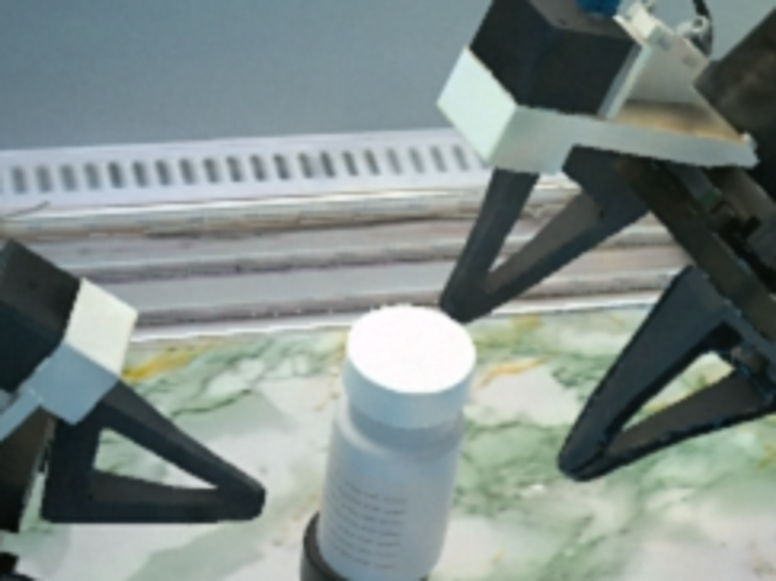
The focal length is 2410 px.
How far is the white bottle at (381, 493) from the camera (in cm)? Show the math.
Actual size ≈ 4.1 cm
Edges: (322, 485), (453, 503)
Size in the image = √((453 − 322)² + (503 − 485)²) = 132 px
Depth = focal length × actual size / size in the image = 2410 × 4.1 / 132 = 74.9 cm
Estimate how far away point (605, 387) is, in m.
0.707
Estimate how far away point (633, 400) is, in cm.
70.9
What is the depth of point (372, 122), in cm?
115.8
